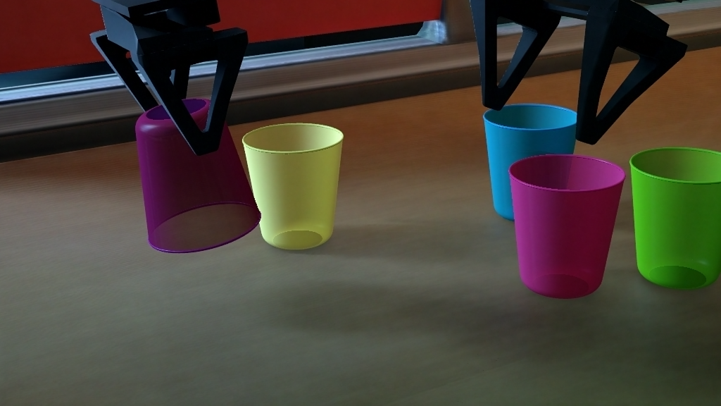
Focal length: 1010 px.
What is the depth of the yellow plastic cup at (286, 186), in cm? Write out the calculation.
Real span: about 6.5 cm
Edge pixels: (252, 186), (337, 186)
Apparent span = 337 - 252 = 85 px
Distance = focal length * real span / apparent span = 1010 * 6.5 / 85 = 77.2 cm
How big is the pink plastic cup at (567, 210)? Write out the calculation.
Real span: about 10.5 cm
Edge pixels: (567, 154), (567, 298)
Apparent span = 298 - 154 = 144 px
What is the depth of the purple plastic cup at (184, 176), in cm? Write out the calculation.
Real span: about 6.6 cm
Edge pixels: (141, 182), (244, 170)
Apparent span = sqrt((244 - 141)^2 + (182 - 170)^2) = 104 px
Distance = focal length * real span / apparent span = 1010 * 6.6 / 104 = 64.1 cm
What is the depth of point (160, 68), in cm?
58.0
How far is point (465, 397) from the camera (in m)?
0.571
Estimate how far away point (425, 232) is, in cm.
80.5
